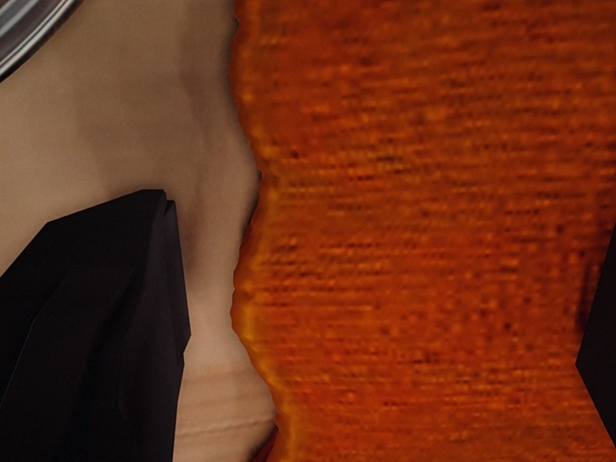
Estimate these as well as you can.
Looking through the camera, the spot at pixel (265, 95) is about 7.6cm away.
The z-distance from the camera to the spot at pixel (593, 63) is 7.6cm.
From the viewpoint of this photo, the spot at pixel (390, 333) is 9.2cm away.
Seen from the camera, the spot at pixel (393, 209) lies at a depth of 8.4cm.
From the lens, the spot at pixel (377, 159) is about 8.0cm away.
